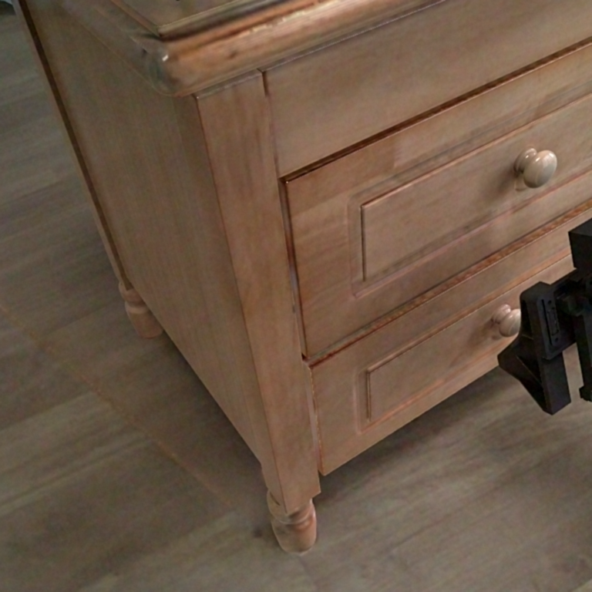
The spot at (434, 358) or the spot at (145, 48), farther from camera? The spot at (434, 358)
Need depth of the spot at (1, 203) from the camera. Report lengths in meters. 1.139 m
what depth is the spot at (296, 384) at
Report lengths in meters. 0.497 m
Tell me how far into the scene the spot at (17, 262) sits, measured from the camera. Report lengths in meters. 1.027 m
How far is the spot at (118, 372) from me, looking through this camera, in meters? 0.856 m
